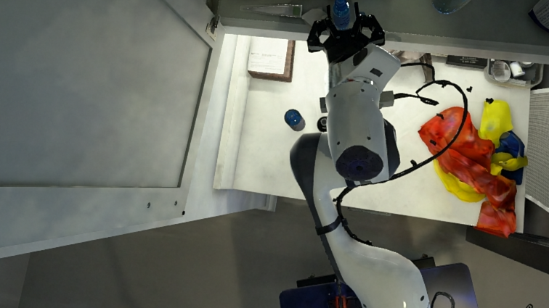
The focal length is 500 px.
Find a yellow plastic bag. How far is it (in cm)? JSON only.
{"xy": [498, 113], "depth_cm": 142.5}
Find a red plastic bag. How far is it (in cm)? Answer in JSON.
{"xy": [502, 191], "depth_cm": 136.7}
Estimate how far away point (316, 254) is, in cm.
232.2
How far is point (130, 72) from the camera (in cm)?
68.0
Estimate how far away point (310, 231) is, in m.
2.347
